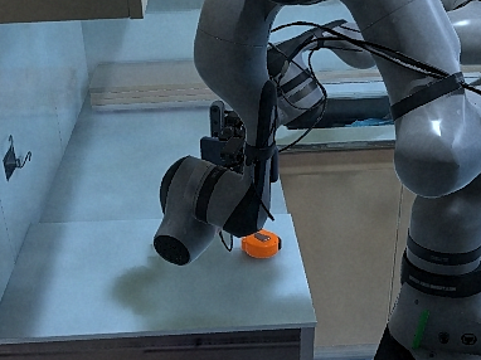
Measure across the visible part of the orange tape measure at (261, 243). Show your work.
Real size ≈ 8.0 cm
Edge pixels: (242, 243), (282, 243)
Apparent size = 282 - 242 = 40 px
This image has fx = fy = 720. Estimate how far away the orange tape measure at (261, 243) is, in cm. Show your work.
Depth = focal length · real size / apparent size = 720 · 8.0 / 40 = 144.0 cm
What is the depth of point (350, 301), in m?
2.33
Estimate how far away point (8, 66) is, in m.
1.47
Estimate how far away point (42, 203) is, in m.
1.70
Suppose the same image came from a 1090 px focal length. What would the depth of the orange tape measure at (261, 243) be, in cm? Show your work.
Depth = focal length · real size / apparent size = 1090 · 8.0 / 40 = 218.0 cm
